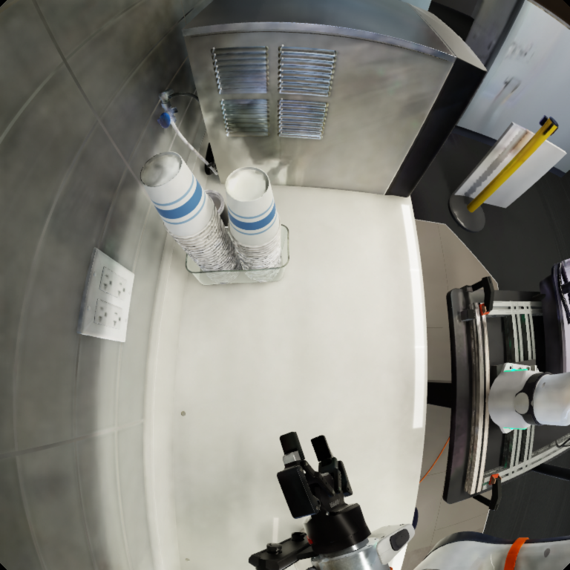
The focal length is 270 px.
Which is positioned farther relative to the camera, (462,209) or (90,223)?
(462,209)

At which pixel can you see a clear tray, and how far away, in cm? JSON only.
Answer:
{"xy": [209, 277], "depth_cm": 56.6}

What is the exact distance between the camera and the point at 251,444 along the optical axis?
522 millimetres

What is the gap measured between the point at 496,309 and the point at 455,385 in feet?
0.767

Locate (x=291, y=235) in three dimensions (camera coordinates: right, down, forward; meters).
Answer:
(0.015, -0.121, 0.665)

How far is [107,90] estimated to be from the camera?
0.254 meters

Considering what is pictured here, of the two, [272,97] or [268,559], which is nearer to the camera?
[268,559]

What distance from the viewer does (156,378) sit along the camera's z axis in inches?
18.22

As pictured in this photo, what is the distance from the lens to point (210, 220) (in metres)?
0.398

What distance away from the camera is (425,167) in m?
0.576

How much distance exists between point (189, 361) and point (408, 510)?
0.654 meters

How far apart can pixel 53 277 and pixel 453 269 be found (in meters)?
1.929

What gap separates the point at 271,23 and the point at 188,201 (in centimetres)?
31.4

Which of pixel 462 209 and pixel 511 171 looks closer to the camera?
pixel 511 171

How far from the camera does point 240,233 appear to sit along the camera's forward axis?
0.411 metres

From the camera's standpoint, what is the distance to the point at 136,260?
42.2cm

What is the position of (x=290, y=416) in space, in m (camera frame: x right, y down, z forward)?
(0.012, 0.283, 0.543)

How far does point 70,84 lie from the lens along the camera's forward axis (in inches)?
7.20
